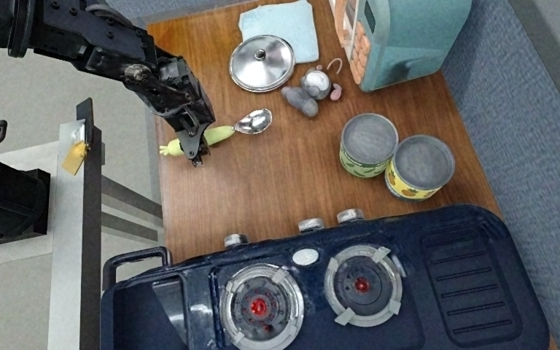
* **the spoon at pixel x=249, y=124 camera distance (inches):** 17.1
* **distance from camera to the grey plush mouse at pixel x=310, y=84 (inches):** 17.4
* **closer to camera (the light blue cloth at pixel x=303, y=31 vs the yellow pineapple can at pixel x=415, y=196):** yellow pineapple can
